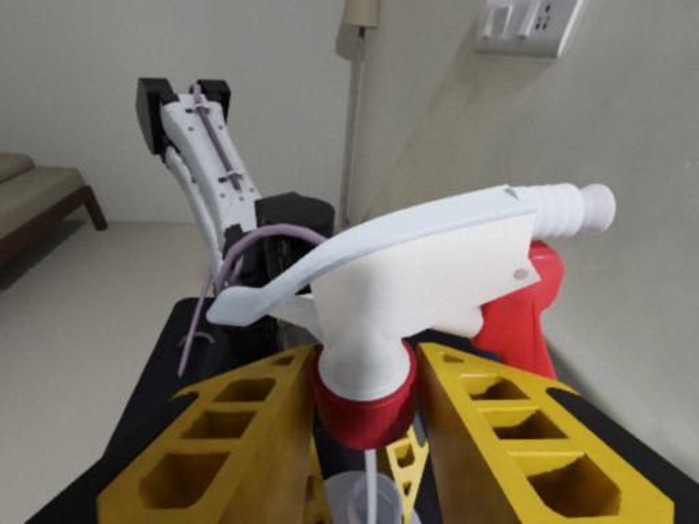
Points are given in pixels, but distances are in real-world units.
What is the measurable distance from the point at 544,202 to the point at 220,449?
0.238 feet

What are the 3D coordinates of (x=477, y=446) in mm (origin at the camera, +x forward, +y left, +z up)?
(47, -20, -29)

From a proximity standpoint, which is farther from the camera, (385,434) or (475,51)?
(475,51)

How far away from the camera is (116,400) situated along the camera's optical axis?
111.0 cm

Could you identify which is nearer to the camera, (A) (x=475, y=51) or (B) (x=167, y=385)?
(B) (x=167, y=385)

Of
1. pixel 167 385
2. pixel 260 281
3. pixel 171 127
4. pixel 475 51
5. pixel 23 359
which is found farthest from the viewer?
pixel 23 359

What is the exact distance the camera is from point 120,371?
1.20m

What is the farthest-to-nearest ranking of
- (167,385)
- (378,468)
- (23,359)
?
(23,359), (167,385), (378,468)

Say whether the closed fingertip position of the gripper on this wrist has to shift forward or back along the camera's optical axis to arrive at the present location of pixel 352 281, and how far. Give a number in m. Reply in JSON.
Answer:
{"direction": "back", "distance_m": 0.030}

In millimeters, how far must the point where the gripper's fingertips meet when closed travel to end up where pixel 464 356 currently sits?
31

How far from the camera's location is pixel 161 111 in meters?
0.33

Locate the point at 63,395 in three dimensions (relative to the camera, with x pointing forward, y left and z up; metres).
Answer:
(1.107, 1.069, -0.497)

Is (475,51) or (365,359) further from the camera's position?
(475,51)

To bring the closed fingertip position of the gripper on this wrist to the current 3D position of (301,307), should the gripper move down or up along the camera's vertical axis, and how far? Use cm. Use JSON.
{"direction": "up", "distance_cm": 1.9}

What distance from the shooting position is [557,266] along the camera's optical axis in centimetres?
6.2

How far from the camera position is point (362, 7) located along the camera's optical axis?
1343 millimetres

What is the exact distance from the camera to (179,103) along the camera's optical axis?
0.33 m

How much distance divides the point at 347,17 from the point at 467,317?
174.8 centimetres

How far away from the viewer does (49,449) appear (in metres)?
0.96

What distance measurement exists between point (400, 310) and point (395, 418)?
3.0 cm

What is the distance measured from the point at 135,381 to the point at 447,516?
1468 millimetres

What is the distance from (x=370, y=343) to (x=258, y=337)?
1.445 ft

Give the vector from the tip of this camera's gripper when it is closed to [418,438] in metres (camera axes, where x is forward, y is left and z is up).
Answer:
(0.081, -0.036, -0.074)

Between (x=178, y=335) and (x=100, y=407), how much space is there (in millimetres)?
930

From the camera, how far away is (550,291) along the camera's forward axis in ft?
0.21

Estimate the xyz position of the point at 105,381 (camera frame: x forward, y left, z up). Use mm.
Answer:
(1164, 957, -469)

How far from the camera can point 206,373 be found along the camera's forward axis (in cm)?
46.1
